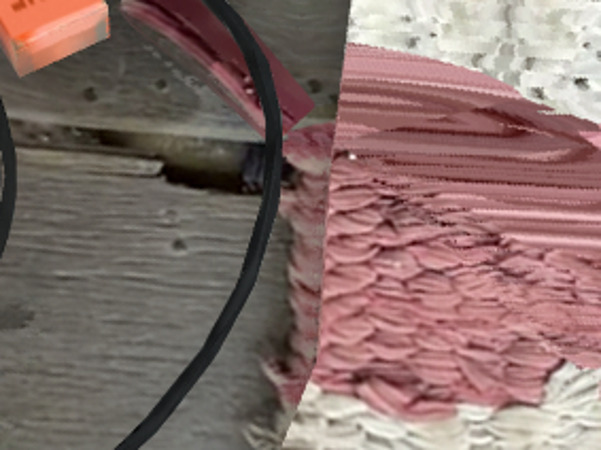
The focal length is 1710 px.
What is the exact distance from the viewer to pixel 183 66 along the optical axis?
2.086 ft

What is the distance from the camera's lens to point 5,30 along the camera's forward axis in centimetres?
61.3

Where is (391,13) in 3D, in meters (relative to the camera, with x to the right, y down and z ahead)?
(0.034, -0.078, 0.631)

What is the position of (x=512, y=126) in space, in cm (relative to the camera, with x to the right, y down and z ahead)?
(7.5, -3.5, 61.4)

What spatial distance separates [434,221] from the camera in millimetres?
595

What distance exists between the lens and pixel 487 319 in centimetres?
58.0

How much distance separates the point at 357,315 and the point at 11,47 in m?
0.161

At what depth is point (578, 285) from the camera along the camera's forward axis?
0.588 meters

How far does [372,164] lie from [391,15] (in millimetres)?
63

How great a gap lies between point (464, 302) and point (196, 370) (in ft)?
0.353

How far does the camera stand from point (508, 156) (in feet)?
1.995

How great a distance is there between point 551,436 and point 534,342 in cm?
3.3

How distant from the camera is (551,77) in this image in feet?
2.047

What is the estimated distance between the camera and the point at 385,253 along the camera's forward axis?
588mm

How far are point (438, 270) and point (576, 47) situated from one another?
106mm

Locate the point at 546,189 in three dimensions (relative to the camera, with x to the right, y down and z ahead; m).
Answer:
(0.086, -0.012, 0.603)

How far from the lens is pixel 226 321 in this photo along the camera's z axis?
525 mm
